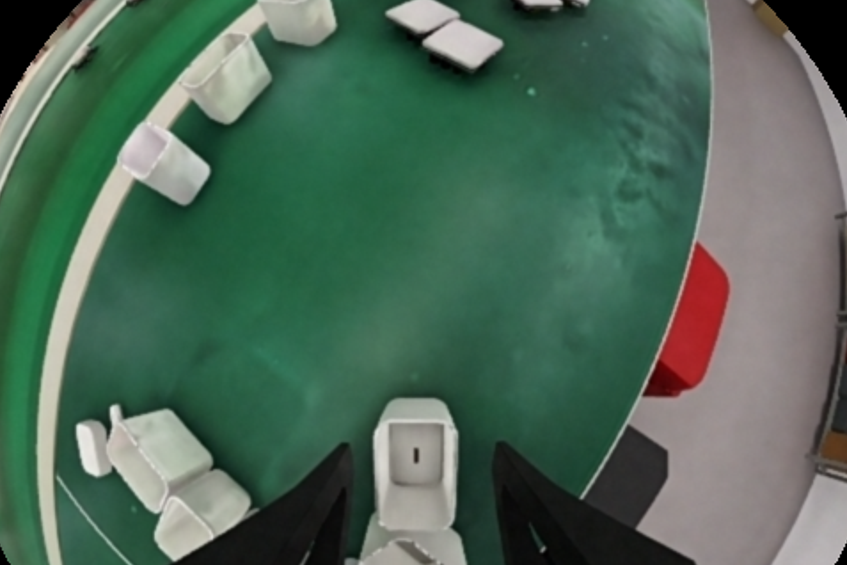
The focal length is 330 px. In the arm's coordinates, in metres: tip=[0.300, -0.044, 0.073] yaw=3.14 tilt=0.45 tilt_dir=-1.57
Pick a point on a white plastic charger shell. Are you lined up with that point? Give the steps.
White plastic charger shell: pixel (430, 464)
Where the gripper would land: (422, 425)
Gap right in the picture ≈ 0.004 m
Gap up in the picture ≈ -0.019 m
Picture right, in the arm's axes = (cos(yaw), sin(yaw)) = (cos(3.14), sin(3.14)) = (-1.000, 0.002)
Picture up, in the arm's axes = (-sin(yaw), cos(yaw)) = (-0.002, -1.000)
Move = gap right × picture right + gap up × picture up = 0.004 × (-1.000, 0.002) + (-0.019) × (-0.002, -1.000) = (-0.004, 0.019) m
Target = tip + move = (0.300, -0.044) + (-0.004, 0.019) = (0.296, -0.025) m
Distance to move = √((-0.004)² + 0.019²) = 0.019 m
Lined up (within 0.02 m)? 0.019 < 0.02, so yes
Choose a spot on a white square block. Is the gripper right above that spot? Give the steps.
White square block: pixel (469, 39)
Where the gripper would land: (422, 425)
Gap right in the picture ≈ 0.030 m
Gap up in the picture ≈ 0.213 m
Picture right, in the arm's axes = (cos(yaw), sin(yaw)) = (cos(3.14), sin(3.14)) = (-1.000, 0.002)
Picture up, in the arm's axes = (-sin(yaw), cos(yaw)) = (-0.002, -1.000)
Move = gap right × picture right + gap up × picture up = 0.030 × (-1.000, 0.002) + 0.213 × (-0.002, -1.000) = (-0.030, -0.213) m
Target = tip + move = (0.300, -0.044) + (-0.030, -0.213) = (0.270, -0.257) m
Distance to move = √((-0.030)² + (-0.213)²) = 0.215 m
Lined up (within 0.02 m)? 0.215 ≥ 0.02, so no
